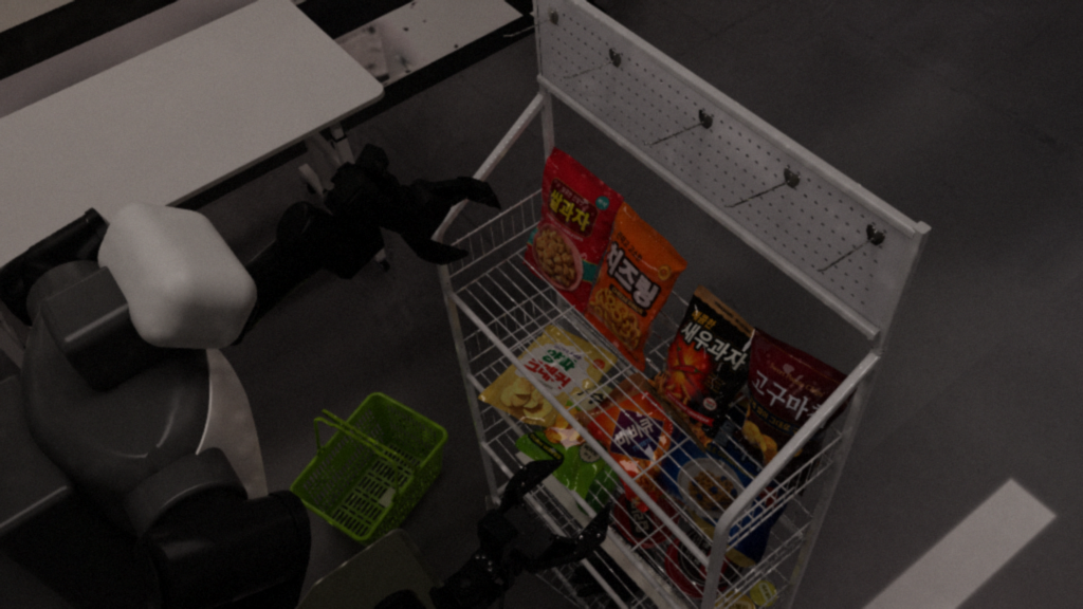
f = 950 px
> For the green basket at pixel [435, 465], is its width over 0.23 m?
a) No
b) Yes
b
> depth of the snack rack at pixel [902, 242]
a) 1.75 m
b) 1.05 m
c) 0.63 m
b
